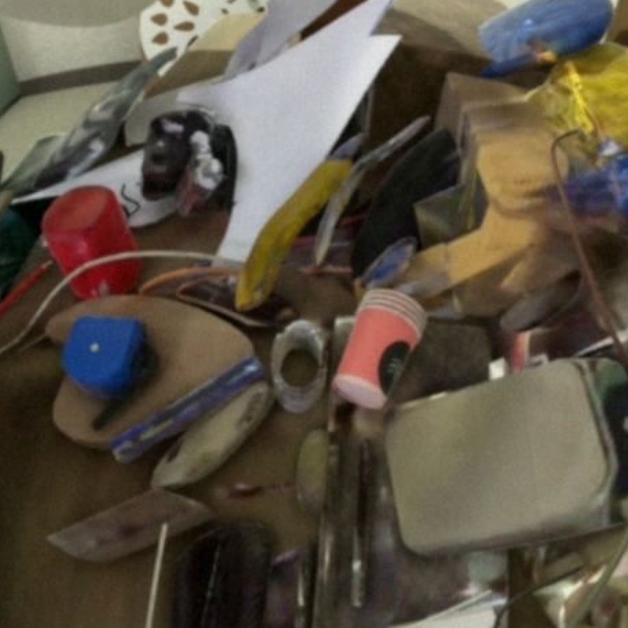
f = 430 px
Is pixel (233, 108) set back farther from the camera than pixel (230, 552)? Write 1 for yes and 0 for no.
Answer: 1
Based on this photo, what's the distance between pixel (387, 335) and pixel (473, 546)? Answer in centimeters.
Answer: 14.7 cm
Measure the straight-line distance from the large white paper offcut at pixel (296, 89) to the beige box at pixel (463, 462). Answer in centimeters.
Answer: 35.4 cm
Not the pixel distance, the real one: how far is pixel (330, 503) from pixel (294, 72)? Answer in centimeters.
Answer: 38.9 cm
